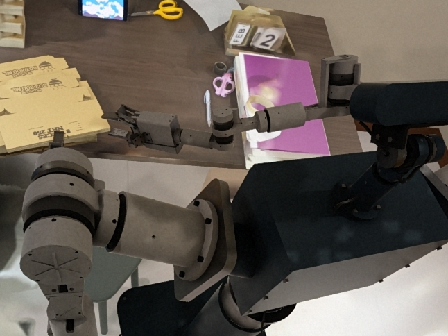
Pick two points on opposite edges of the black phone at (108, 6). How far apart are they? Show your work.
Physical size ≈ 16.3 cm
Edge pixels: (77, 2), (128, 9)
Size in pixels = √((128 - 77)² + (9 - 2)²) = 51 px
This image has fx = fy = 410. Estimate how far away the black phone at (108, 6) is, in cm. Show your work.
Depth = focal length · physical size / size in pixels = 410 · 16.3 / 51 = 131.0 cm
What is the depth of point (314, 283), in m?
0.604
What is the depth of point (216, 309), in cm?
98.9
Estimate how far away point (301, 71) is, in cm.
141.4
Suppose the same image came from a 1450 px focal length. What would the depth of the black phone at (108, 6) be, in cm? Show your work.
Depth = focal length · physical size / size in pixels = 1450 · 16.3 / 51 = 463.4 cm
